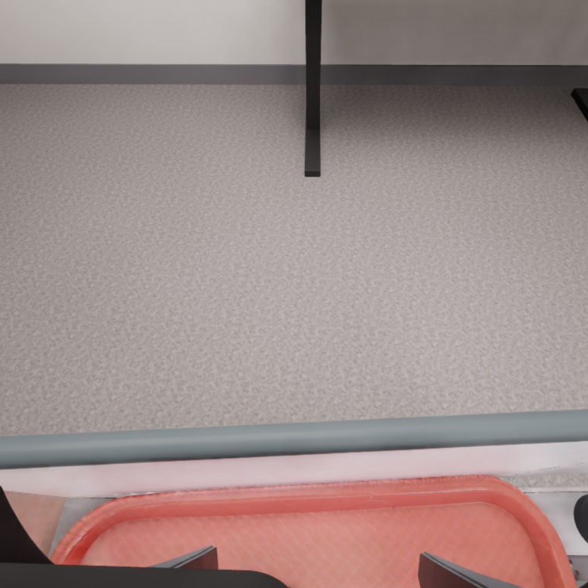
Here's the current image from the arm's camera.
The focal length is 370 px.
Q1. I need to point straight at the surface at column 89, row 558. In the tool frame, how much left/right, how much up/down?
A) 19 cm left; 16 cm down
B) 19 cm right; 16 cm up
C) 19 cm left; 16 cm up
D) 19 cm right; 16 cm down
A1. A)

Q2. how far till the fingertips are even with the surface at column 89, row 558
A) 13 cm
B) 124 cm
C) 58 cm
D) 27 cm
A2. A)

